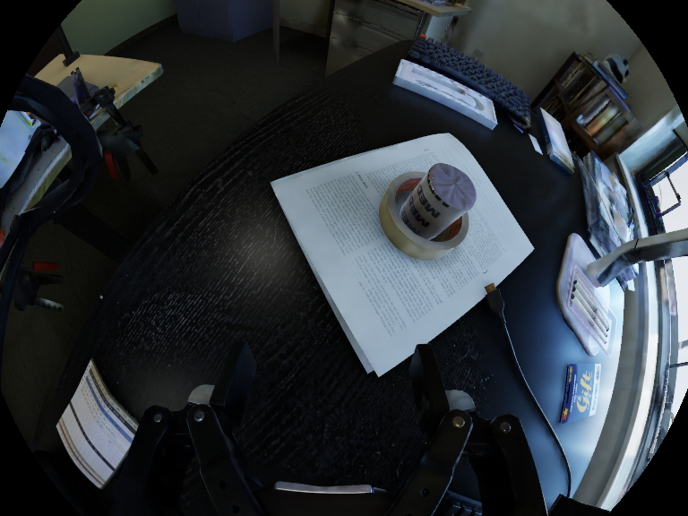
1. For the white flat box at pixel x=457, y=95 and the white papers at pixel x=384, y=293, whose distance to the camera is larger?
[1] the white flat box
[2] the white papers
[1]
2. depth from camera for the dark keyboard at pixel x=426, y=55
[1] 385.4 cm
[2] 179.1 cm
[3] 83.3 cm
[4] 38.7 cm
[4]
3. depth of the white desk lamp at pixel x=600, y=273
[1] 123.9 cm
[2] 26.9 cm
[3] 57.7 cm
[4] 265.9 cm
[2]
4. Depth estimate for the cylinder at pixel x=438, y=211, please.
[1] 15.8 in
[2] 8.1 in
[2]
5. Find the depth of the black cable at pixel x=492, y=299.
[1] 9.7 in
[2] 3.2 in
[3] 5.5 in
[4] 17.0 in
[1]
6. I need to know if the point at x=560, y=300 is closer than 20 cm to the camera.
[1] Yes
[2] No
[2]
